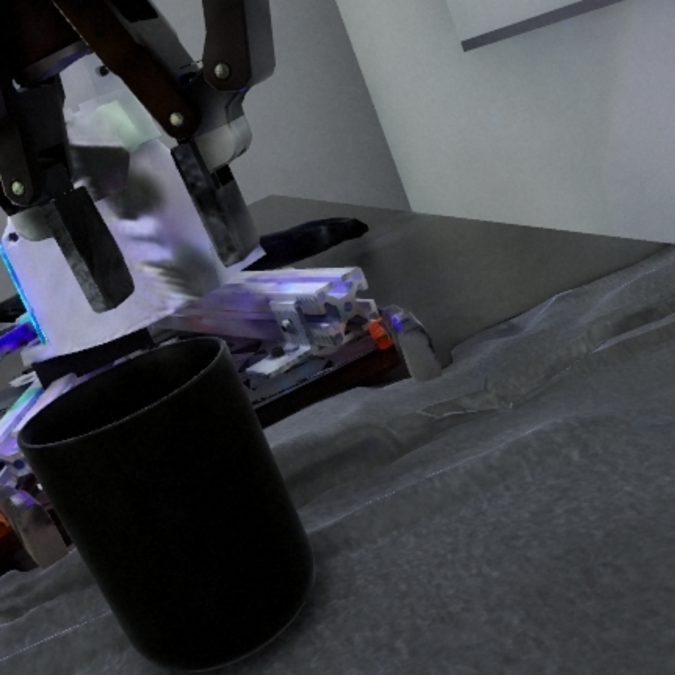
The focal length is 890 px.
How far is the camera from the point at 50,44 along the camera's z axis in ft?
0.819

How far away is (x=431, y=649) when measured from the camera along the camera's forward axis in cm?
29.3

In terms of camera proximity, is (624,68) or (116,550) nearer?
(116,550)

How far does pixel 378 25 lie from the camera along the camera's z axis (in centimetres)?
198.7

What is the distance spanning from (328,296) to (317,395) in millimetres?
68

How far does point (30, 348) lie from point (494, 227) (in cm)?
39.6

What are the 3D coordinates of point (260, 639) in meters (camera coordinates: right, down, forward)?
(-0.027, 0.108, 0.317)

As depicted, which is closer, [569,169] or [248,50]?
[248,50]

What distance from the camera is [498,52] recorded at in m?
1.541

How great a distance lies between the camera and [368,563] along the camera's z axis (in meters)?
0.356

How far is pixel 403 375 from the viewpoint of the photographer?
0.527 meters

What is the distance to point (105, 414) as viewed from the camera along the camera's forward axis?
1.184 ft

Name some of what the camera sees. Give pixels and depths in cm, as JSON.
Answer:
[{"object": "black cup", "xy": [154, 458], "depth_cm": 29.0}]

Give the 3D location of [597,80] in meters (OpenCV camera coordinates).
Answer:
(0.379, -0.375, 1.311)

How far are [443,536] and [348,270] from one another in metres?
0.262

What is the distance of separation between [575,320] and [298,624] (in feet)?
0.772

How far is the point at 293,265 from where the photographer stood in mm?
954
